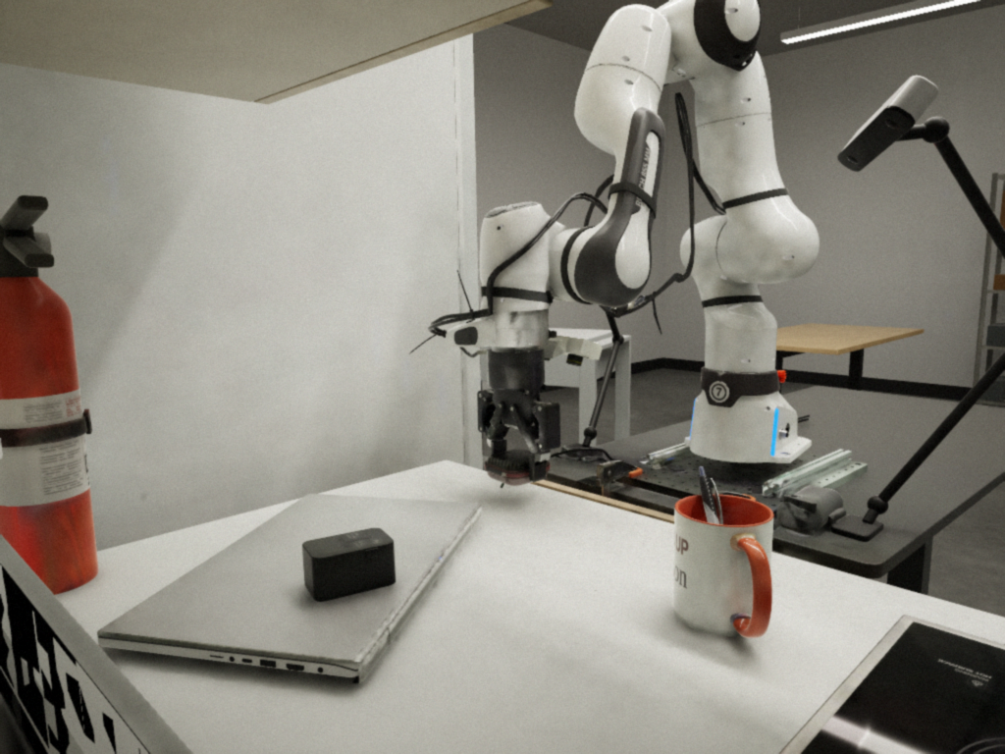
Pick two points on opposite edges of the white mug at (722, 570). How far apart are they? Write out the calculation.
Actual size ≈ 12.6 cm
Opposite edges: (721, 636), (724, 494)
Apparent size = sqrt((724 - 721)^2 + (636 - 494)^2) = 142 px
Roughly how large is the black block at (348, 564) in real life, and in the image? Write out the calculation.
Actual size ≈ 8.1 cm
Opposite edges: (304, 573), (394, 555)
Apparent size = sqrt((394 - 304)^2 + (573 - 555)^2) = 92 px
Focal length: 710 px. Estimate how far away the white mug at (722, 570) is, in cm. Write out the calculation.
Distance = focal length * actual size / apparent size = 710 * 12.6 / 142 = 63.0 cm
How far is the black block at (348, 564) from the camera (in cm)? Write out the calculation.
Distance = focal length * actual size / apparent size = 710 * 8.1 / 92 = 62.5 cm
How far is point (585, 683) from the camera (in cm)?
53.3
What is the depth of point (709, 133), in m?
1.07
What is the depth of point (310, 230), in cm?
101.1
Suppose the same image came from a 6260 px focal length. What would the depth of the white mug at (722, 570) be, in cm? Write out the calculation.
Distance = focal length * actual size / apparent size = 6260 * 12.6 / 142 = 555.5 cm
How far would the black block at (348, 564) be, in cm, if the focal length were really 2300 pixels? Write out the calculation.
Distance = focal length * actual size / apparent size = 2300 * 8.1 / 92 = 202.5 cm
